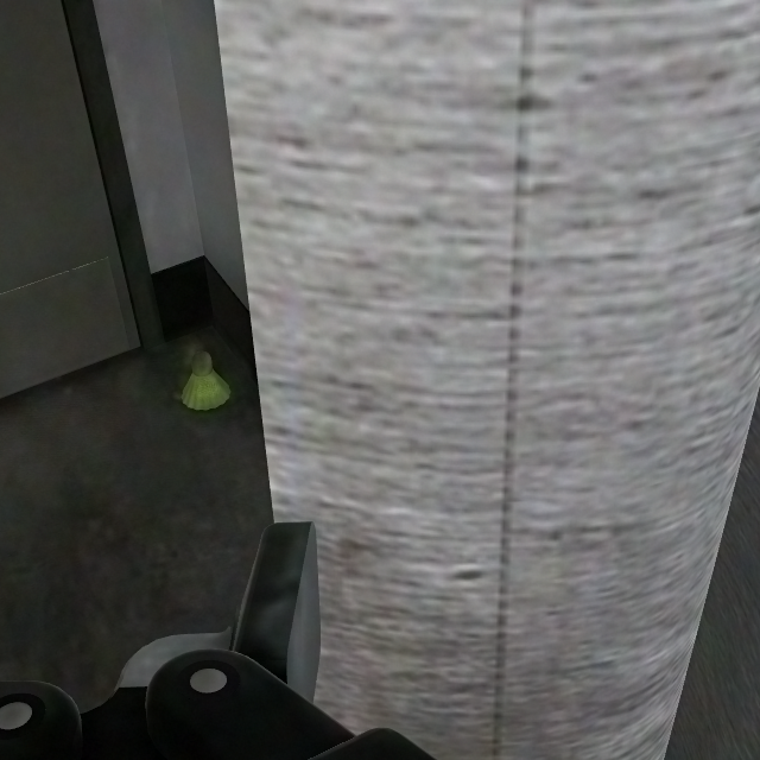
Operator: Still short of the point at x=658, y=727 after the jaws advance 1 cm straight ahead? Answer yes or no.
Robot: yes
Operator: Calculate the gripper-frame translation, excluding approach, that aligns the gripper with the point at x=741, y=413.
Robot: Correction is 2.0 cm to the right and 1.8 cm up.
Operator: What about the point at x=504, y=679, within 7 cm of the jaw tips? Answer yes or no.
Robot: yes
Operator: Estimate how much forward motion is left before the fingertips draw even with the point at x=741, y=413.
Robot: Around 0.7 cm to go.
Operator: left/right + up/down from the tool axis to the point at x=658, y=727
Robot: Slide 1.7 cm to the right and 5.3 cm down.
